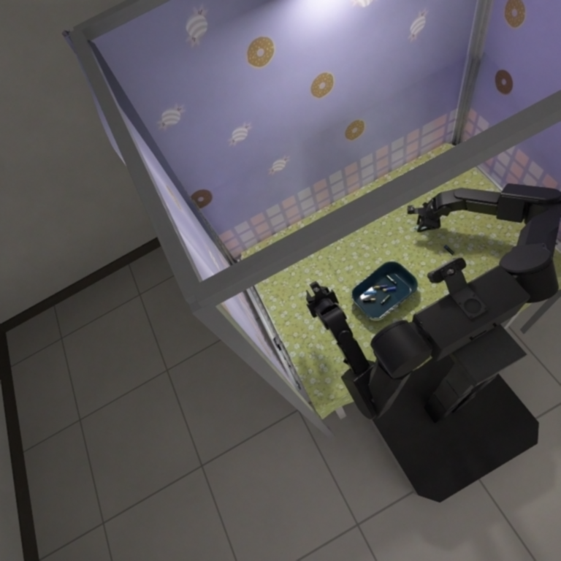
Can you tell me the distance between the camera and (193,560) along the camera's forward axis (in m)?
1.999

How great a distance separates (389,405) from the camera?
51.78 inches

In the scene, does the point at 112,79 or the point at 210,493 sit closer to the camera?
the point at 112,79

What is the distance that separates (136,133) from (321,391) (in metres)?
1.055

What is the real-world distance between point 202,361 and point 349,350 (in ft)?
4.545

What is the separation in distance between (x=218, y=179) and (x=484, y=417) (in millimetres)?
1522

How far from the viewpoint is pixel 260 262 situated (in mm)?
529

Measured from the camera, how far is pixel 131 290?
2798 mm

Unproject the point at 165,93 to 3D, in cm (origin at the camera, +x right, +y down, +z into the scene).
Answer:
(-32.2, -52.4, 113.3)

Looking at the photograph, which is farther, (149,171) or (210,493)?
(210,493)

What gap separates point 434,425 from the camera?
1.817 meters

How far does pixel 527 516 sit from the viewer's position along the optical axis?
1798mm

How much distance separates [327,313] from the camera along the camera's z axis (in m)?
1.294

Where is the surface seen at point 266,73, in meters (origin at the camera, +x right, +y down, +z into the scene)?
(-0.041, -0.627, 1.228)

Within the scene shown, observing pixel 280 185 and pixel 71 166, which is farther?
pixel 71 166

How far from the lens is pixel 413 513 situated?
6.210 feet

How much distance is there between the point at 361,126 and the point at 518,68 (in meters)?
0.547

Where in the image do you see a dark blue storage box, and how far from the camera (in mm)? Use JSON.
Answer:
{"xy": [400, 275], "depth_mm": 1624}
